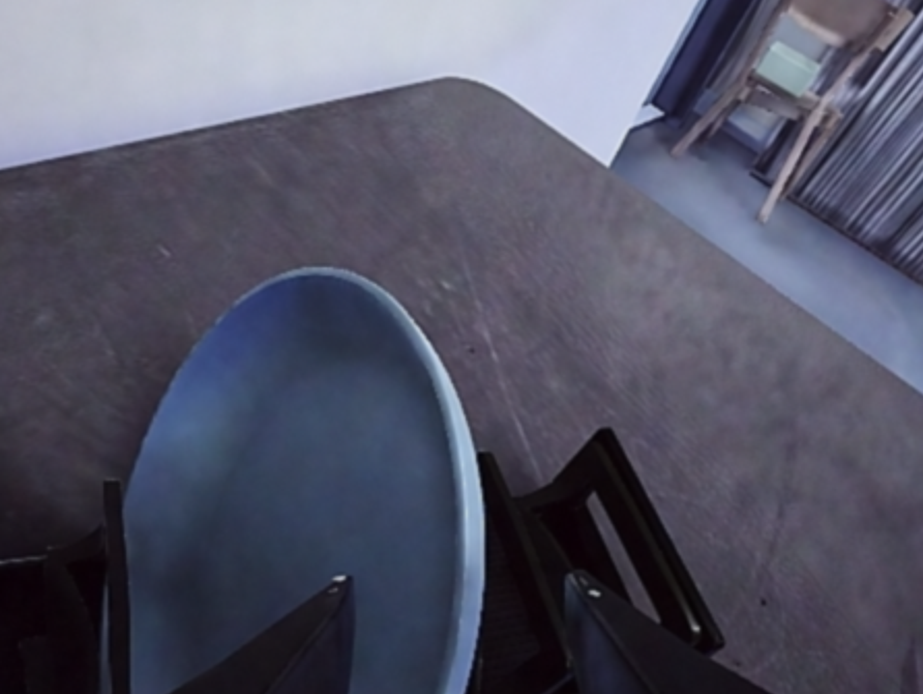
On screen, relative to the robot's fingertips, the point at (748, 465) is higher.
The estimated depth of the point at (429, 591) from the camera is 19.4 cm.
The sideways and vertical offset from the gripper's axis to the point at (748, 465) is 20.7 cm to the right and 10.6 cm down.
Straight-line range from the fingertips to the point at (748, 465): 41.5 cm.
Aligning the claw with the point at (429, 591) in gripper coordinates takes 0.8 cm to the left and 3.3 cm down.
